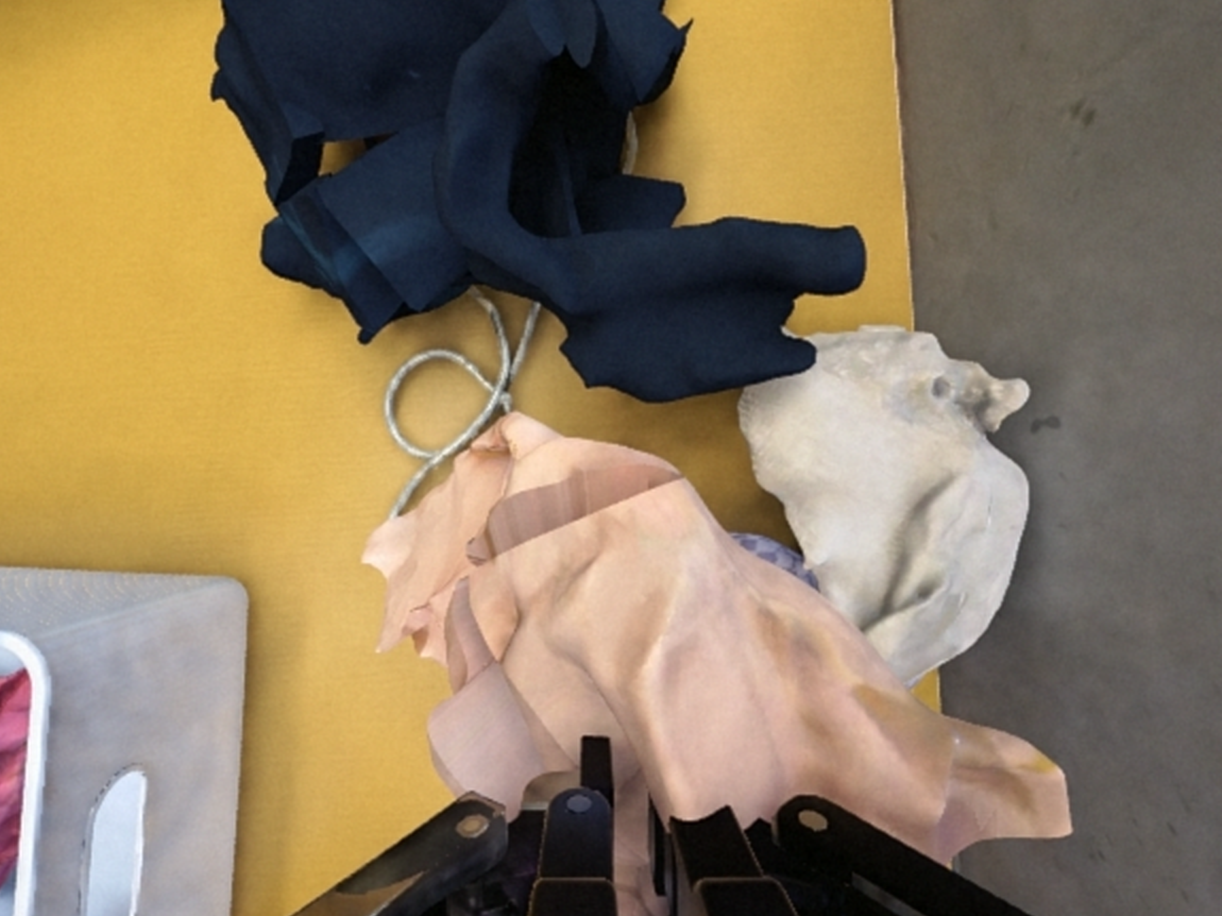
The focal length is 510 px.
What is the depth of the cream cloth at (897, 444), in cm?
28.7
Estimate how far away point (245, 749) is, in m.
0.386
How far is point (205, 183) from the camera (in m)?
0.400
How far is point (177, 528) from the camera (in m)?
0.392
